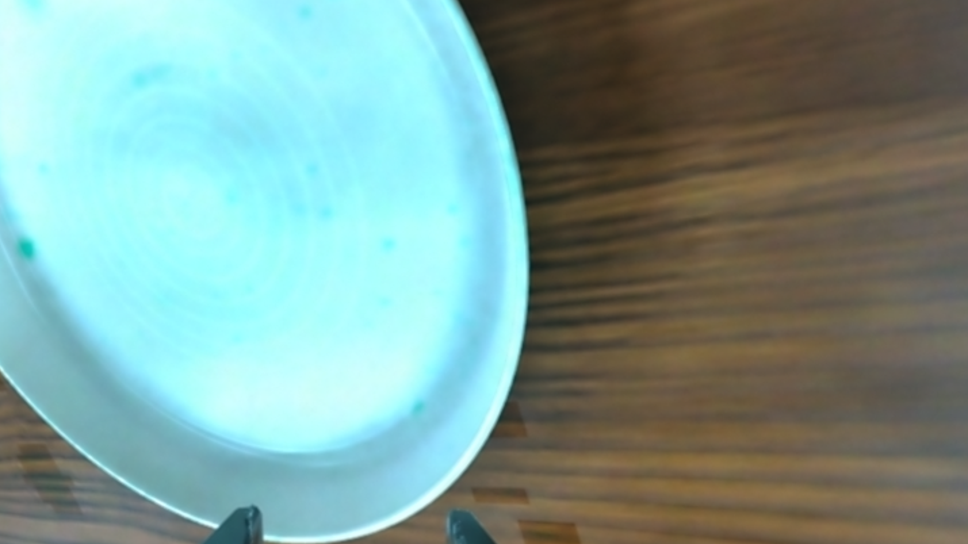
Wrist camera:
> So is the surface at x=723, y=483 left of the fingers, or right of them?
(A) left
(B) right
B
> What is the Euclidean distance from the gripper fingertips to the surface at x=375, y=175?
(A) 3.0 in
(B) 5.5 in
A
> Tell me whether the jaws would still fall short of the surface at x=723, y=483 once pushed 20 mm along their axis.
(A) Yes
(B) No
A
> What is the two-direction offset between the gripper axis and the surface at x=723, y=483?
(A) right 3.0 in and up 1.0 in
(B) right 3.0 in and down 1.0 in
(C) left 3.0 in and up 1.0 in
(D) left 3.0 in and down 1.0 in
B
